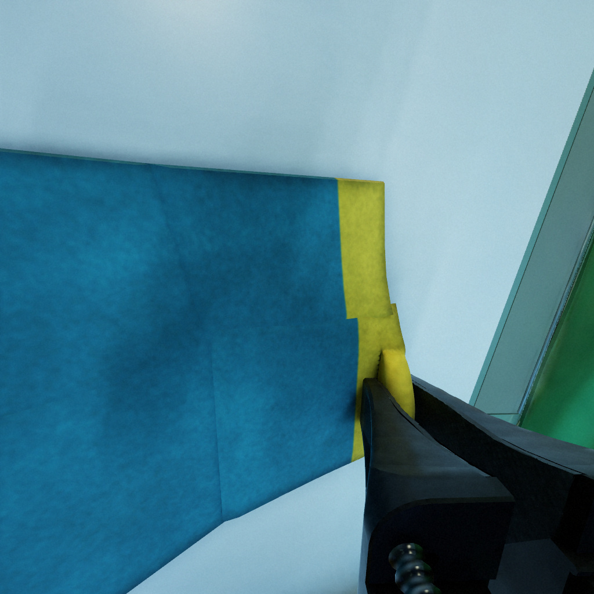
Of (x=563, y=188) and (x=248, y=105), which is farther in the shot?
(x=563, y=188)

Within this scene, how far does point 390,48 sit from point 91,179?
113mm

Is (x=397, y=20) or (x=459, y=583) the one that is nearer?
(x=459, y=583)

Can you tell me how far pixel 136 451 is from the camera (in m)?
0.073

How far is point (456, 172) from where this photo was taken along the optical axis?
0.394ft

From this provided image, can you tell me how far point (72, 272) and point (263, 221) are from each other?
52 millimetres

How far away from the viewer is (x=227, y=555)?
0.105 metres

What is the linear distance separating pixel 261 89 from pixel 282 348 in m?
0.086

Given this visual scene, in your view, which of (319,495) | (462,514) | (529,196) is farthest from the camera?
(529,196)

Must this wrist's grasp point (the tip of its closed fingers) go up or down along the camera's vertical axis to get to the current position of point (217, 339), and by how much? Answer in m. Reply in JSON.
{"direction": "up", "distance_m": 0.032}

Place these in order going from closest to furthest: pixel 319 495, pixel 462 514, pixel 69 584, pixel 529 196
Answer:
pixel 462 514, pixel 69 584, pixel 319 495, pixel 529 196

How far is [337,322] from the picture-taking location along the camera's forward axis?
3.90 inches

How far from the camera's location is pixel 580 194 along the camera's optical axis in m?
0.186

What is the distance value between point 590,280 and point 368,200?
0.253 m

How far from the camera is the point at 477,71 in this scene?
11.3 cm

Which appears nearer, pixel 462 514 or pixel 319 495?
pixel 462 514

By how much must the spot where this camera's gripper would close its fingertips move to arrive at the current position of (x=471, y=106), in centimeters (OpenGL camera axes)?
(4.2, 13.9, 0.0)

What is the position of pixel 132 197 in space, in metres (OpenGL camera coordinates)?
(-0.043, 0.026, -0.062)

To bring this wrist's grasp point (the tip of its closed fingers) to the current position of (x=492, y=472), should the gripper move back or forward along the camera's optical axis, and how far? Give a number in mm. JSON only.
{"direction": "back", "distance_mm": 52}

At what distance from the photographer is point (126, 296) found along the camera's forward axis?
0.213 feet

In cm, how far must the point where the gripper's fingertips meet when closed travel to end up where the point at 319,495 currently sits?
6.6

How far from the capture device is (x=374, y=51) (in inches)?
3.47

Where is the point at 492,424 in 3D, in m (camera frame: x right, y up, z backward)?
(0.058, -0.038, -0.071)

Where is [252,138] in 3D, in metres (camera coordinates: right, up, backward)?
(-0.014, 0.051, -0.076)

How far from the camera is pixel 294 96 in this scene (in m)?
0.079

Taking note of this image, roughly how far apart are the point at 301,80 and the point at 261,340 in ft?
0.291

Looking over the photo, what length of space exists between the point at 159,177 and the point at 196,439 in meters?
0.084
